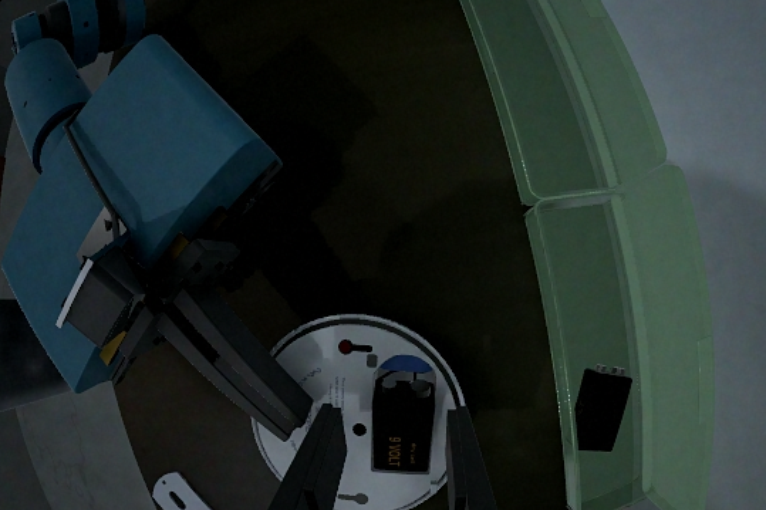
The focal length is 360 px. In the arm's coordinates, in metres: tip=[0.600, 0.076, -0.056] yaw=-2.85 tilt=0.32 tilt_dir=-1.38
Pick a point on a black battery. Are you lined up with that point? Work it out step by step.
Black battery: pixel (392, 431)
Spot straight below the gripper: (396, 420)
Gap right in the picture ~ -0.002 m
Gap up in the picture ~ -0.006 m
Picture right, in the arm's axes = (cos(yaw), sin(yaw)) = (cos(-2.85), sin(-2.85)) = (-0.958, -0.287)
Picture up, in the arm's axes = (-sin(yaw), cos(yaw)) = (0.287, -0.958)
Move = gap right * picture right + gap up * picture up = -0.002 * (-0.958, -0.287) + (-0.006) * (0.287, -0.958) = (0.000, 0.006) m
New position = tip + move = (0.600, 0.076) + (0.000, 0.006) = (0.600, 0.082) m
Length of the move = sqrt(0.000**2 + 0.006**2) = 0.006 m
Lined up (within 0.02 m)? 0.006 < 0.02, so yes
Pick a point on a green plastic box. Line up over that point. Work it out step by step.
Green plastic box: pixel (614, 255)
Spot straight below the gripper: (396, 420)
Gap right in the picture ~ 0.123 m
Gap up in the picture ~ 0.074 m
Picture right, in the arm's axes = (cos(yaw), sin(yaw)) = (cos(-2.85), sin(-2.85)) = (-0.958, -0.287)
Picture up, in the arm's axes = (-sin(yaw), cos(yaw)) = (0.287, -0.958)
Move = gap right * picture right + gap up * picture up = 0.123 * (-0.958, -0.287) + 0.074 * (0.287, -0.958) = (-0.097, -0.106) m
New position = tip + move = (0.600, 0.076) + (-0.097, -0.106) = (0.503, -0.030) m
Length of the move = sqrt((-0.097)**2 + (-0.106)**2) = 0.144 m
Lined up before the move (within 0.02 m)? 0.144 >= 0.02, so no
